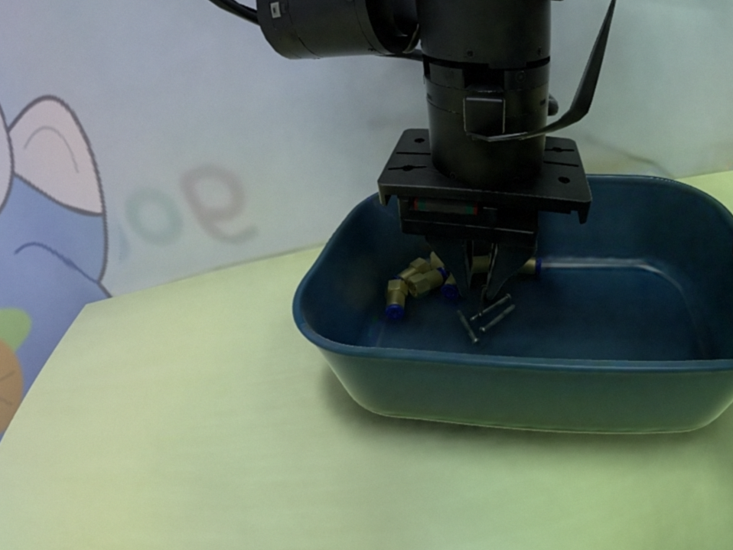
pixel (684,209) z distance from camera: 19.7 cm
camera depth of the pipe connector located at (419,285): 26.2 cm
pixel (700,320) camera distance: 17.8 cm
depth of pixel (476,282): 27.0 cm
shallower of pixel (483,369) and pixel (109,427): pixel (483,369)
